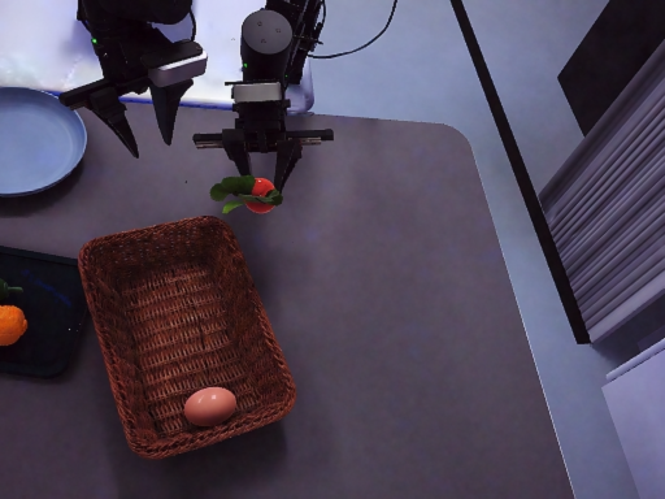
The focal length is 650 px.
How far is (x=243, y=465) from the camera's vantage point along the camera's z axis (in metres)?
0.767

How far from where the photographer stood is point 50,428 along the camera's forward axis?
739 millimetres

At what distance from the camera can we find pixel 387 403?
85.4cm

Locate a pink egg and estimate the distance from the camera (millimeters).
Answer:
(196, 411), 740 millimeters

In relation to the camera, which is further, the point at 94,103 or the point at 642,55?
the point at 642,55

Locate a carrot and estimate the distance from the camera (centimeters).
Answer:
(253,199), 72.8 centimeters

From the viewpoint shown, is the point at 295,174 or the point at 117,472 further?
the point at 295,174

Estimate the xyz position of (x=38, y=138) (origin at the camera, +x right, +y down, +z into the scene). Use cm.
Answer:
(-42.6, -16.1, 94.4)

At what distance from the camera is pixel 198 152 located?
1006 millimetres

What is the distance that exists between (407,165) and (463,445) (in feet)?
1.540

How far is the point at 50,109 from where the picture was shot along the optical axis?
970mm

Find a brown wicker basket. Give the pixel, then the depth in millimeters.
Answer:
[283, 398], 766 millimeters

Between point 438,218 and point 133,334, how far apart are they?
504 mm

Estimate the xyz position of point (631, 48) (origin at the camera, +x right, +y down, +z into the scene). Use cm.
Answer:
(101.2, -67.8, 220.5)

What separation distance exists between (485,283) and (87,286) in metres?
0.571

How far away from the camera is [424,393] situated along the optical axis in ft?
2.870

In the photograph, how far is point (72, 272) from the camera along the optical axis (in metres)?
0.842

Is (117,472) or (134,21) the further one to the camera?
(117,472)

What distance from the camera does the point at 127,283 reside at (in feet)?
2.770

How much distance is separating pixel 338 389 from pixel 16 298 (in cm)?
41.9
